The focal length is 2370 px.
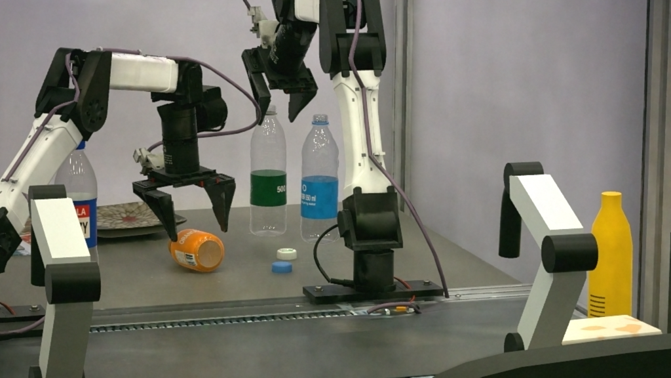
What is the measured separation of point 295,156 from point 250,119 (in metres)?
0.112

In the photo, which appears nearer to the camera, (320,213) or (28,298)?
(28,298)

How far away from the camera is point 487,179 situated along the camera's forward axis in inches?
159.49

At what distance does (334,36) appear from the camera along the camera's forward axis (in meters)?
3.650

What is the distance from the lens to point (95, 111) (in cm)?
356.7

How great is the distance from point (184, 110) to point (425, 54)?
2.283ft

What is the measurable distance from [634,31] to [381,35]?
1.411ft

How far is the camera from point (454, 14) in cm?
417.2

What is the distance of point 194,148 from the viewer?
12.473ft

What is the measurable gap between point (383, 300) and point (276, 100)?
825 millimetres

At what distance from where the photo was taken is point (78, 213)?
12.018 ft

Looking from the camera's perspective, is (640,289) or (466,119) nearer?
(640,289)

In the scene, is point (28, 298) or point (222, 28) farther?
point (222, 28)

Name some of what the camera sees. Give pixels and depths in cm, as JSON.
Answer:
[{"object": "clear bottle", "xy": [263, 178], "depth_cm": 406.0}, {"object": "orange bottle", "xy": [192, 254], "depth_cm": 379.0}]

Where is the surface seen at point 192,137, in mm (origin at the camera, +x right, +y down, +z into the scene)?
(-229, -82, 3794)

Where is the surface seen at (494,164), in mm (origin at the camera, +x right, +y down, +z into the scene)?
(269, -42, 4017)

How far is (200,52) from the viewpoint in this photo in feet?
14.140

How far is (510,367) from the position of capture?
193.4 cm
